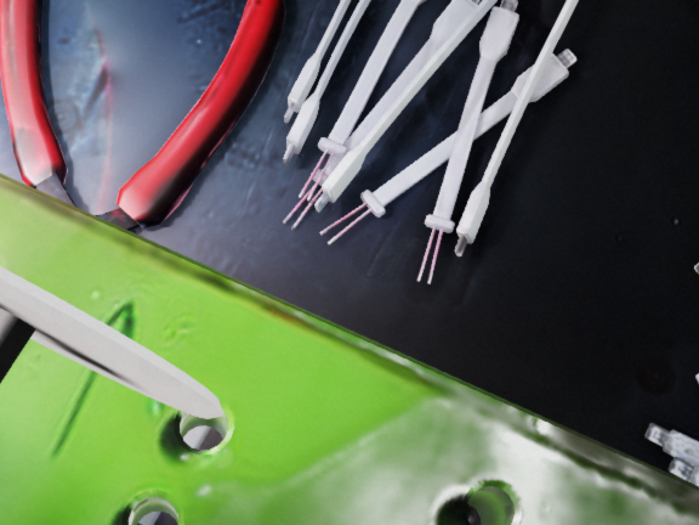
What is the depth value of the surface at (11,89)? It's roughly 41.7 centimetres from the lens.
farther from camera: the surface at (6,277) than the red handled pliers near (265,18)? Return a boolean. false
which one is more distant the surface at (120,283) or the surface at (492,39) That's the surface at (492,39).
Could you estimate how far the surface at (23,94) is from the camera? About 41.7 centimetres.
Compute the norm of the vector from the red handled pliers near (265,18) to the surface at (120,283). Somewhere around 20.5 centimetres.
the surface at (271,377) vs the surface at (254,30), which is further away The surface at (254,30) is the farther one.
